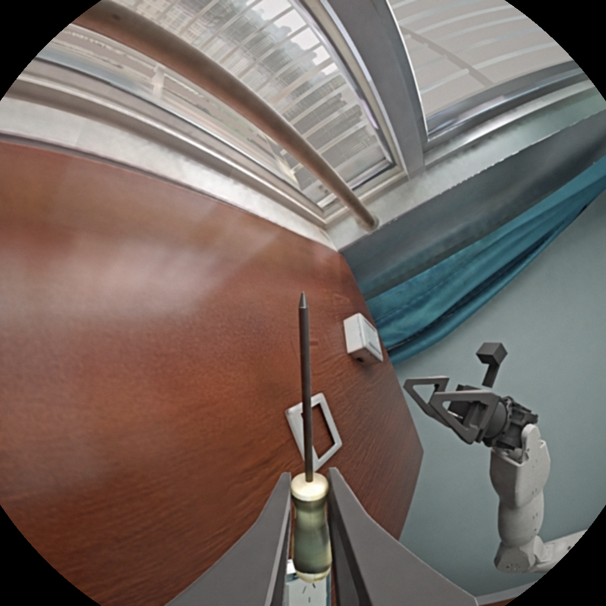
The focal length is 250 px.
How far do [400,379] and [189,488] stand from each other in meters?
1.551

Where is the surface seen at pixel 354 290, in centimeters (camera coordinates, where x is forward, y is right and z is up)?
(71.7, 15.0, 3.7)

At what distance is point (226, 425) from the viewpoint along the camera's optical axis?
0.206 meters

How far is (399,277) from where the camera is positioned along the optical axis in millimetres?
1496

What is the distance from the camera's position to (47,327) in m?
0.111

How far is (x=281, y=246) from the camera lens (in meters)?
0.462

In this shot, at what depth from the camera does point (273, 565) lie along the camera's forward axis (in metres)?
0.035

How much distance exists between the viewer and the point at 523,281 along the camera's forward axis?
1078 mm

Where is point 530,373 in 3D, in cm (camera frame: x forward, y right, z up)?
(102.9, 137.2, -42.3)

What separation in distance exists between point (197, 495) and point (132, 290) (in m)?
0.182

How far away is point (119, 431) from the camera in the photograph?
12.8 centimetres

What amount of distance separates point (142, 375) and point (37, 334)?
3.59 inches

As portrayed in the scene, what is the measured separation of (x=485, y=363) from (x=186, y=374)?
0.387 m

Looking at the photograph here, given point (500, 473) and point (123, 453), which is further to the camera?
point (500, 473)

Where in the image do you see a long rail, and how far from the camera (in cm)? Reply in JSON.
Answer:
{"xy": [204, 75], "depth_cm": 17.2}

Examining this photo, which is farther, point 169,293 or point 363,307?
point 363,307

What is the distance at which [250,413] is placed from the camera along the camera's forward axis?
23.5 cm

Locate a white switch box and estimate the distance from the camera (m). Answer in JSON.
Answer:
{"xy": [370, 348], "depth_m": 0.480}

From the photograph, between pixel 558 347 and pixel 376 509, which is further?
pixel 558 347
